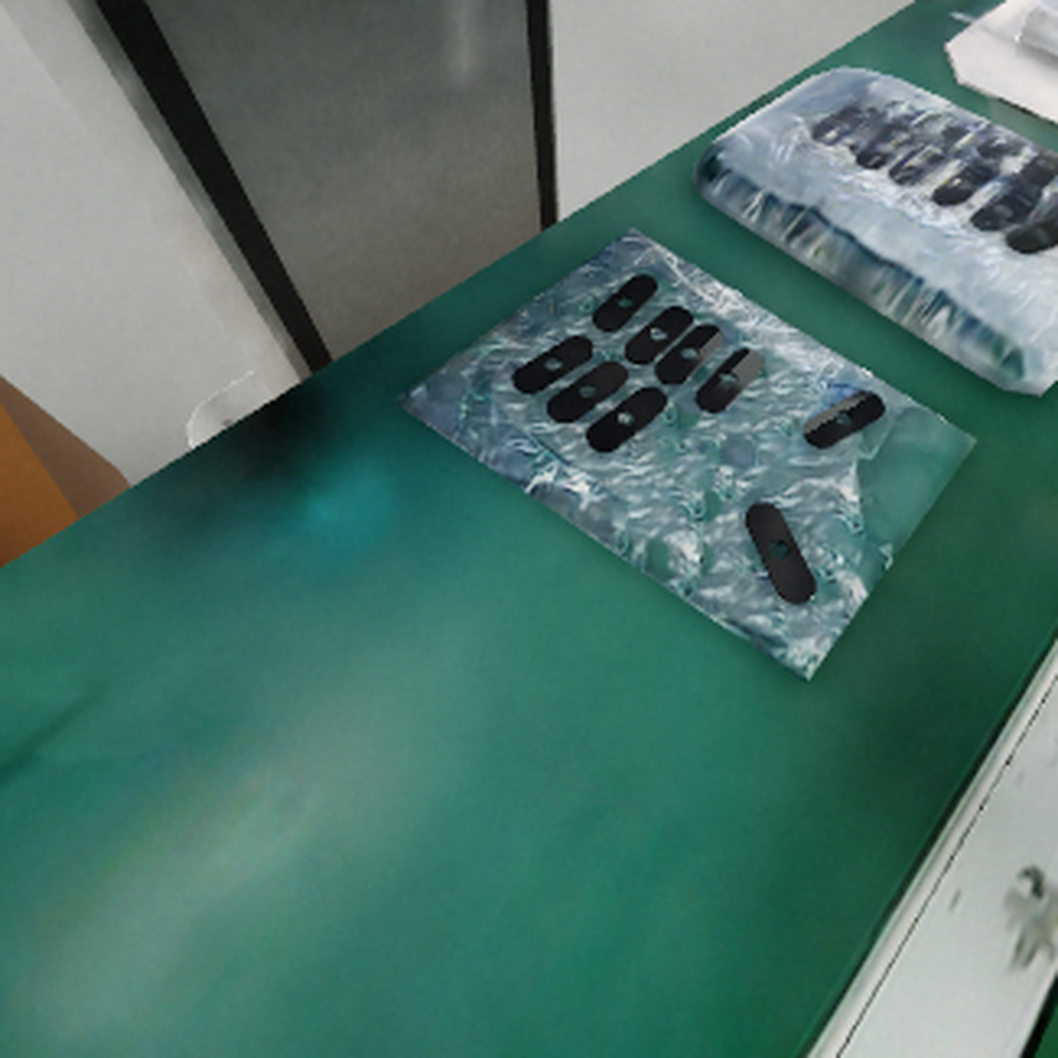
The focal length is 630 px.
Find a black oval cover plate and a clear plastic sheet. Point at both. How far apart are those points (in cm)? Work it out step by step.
Black oval cover plate: at (792, 577), depth ~ 23.2 cm
Clear plastic sheet: at (659, 489), depth ~ 25.3 cm
Offset across the image ~ 5.7 cm
Depth offset = 25.3 - 23.2 = 2.1 cm
Total distance = sqrt(offset across the image**2 + depth offset**2) = sqrt(5.7**2 + 2.1**2) = 6.1 cm
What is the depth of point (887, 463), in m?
0.263
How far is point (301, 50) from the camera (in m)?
0.271
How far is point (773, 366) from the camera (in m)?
0.288
